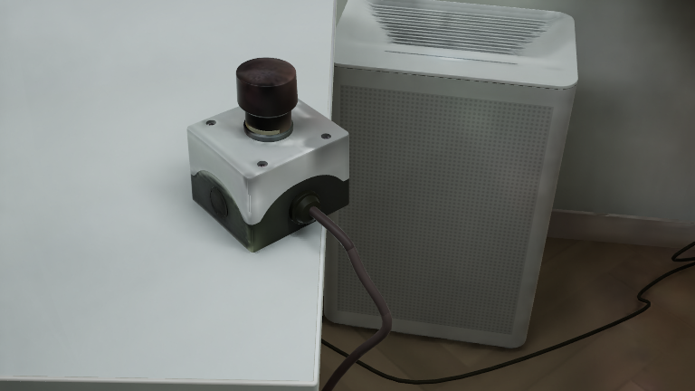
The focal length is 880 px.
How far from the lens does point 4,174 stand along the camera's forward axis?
1.998 feet

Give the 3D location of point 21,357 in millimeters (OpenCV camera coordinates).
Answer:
(-177, 88, 475)

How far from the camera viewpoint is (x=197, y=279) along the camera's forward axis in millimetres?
527

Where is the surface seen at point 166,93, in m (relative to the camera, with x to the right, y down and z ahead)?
(-0.145, -0.081, 0.699)

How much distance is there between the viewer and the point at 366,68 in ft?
3.904

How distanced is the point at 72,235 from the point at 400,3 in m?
0.914

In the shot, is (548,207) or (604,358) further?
(604,358)

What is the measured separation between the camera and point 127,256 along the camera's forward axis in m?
0.542

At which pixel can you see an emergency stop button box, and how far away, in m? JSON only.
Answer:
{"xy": [273, 148], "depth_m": 0.538}

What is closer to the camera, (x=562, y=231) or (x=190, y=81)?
(x=190, y=81)

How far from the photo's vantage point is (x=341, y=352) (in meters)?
1.446

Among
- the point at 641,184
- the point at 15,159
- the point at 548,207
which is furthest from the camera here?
the point at 641,184

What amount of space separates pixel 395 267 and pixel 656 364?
0.468m

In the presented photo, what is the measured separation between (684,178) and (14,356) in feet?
4.539

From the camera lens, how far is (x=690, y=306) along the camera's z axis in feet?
5.116

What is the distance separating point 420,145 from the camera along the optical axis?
49.12 inches

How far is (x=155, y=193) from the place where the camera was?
594 millimetres

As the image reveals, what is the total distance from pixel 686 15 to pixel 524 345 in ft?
1.969
